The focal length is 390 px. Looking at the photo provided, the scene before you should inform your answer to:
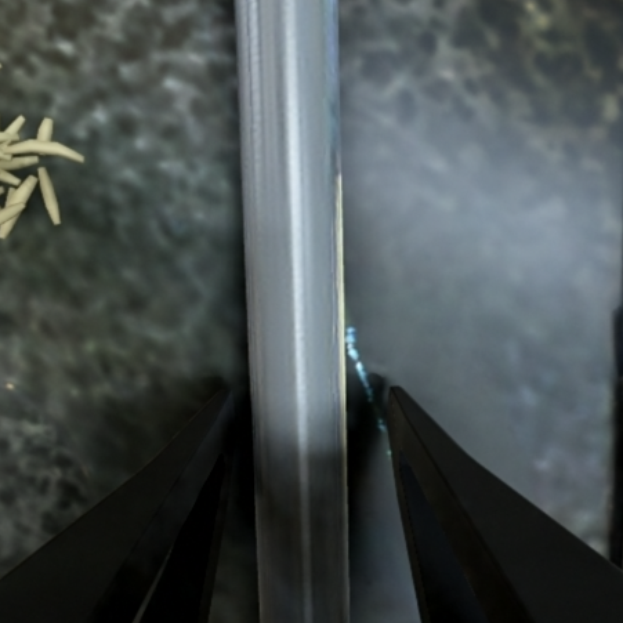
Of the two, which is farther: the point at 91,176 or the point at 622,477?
the point at 622,477

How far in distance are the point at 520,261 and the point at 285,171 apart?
0.071 metres

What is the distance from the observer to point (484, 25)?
9.1 cm

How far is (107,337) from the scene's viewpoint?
0.113m

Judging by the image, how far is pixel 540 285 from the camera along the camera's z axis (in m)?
0.109

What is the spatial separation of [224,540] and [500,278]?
110 millimetres

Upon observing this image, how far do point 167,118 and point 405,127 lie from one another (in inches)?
2.49

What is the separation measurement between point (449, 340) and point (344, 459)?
4.2cm

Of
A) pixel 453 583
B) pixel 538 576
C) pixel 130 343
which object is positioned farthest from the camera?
pixel 130 343

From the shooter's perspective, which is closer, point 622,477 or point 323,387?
point 323,387

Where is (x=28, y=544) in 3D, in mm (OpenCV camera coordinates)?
(-83, 66, 129)

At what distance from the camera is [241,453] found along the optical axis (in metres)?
0.121

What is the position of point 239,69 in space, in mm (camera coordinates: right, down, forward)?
(-16, -53, 78)

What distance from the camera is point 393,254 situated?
0.107 metres

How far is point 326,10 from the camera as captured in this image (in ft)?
0.241

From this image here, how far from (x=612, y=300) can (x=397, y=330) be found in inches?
2.38

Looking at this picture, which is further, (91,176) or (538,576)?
(91,176)

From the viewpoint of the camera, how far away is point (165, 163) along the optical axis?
0.101 m

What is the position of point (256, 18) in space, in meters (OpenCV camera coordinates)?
(-0.011, -0.060, 0.072)

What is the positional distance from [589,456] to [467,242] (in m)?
0.072

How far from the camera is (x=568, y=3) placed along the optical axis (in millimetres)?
90

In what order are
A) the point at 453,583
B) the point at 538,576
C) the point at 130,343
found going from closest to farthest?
the point at 538,576 → the point at 453,583 → the point at 130,343

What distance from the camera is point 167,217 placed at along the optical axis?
0.342ft
